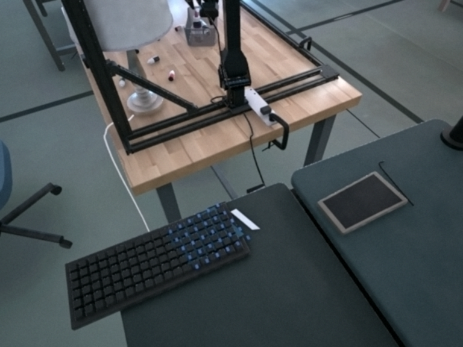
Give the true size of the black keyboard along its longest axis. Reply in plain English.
Taking its longest dimension, the black keyboard measures about 35.6 cm.
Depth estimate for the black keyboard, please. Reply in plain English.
In camera coordinates, the black keyboard has a depth of 61.0 cm.
